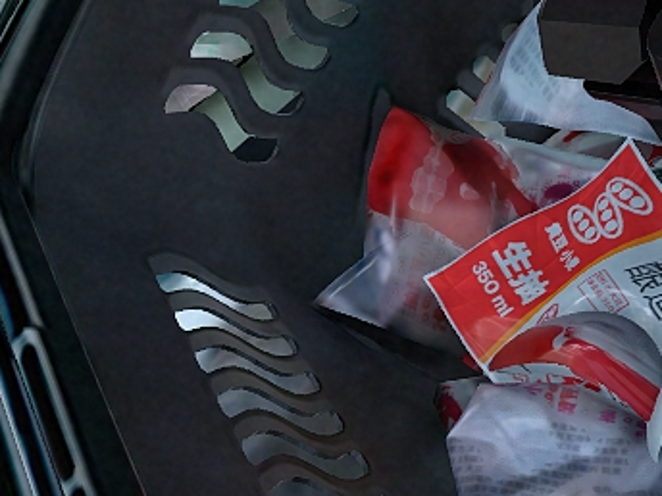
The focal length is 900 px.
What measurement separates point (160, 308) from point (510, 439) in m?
0.139

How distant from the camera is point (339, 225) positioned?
1.505ft

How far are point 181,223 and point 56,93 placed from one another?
73mm

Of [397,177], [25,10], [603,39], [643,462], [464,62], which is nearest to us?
[603,39]

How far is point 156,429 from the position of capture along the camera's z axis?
275 millimetres

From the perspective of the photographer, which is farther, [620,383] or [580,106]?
[580,106]

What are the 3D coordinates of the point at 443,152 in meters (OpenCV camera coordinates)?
(0.055, -0.046, 0.436)

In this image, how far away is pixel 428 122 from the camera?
448mm

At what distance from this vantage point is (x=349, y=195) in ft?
1.501

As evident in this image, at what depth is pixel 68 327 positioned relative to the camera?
0.940 feet

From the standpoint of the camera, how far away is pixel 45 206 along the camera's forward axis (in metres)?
0.338

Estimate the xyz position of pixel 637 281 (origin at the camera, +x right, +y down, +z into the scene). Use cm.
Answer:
(11.9, 1.3, 33.8)

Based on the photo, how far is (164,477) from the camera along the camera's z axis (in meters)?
0.259

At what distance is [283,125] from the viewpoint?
0.421m

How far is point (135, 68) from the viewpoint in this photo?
0.370m

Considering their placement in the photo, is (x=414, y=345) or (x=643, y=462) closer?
(x=643, y=462)

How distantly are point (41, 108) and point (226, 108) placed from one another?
0.347m

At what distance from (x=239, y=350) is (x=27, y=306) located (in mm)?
89

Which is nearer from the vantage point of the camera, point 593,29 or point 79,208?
point 593,29

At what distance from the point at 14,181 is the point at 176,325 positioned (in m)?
0.079

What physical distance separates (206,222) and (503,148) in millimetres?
158

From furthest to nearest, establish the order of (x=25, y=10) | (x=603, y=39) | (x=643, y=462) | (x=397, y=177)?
1. (x=397, y=177)
2. (x=25, y=10)
3. (x=643, y=462)
4. (x=603, y=39)

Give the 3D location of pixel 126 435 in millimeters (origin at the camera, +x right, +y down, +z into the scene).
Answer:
(-59, 55, 264)
